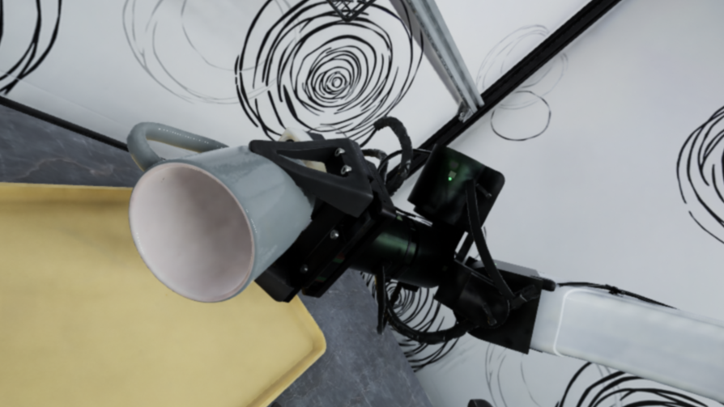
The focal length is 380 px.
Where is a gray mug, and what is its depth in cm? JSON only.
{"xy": [215, 196], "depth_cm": 27.1}
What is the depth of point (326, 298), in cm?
62.4
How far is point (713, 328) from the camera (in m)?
0.268
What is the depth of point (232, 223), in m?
0.278
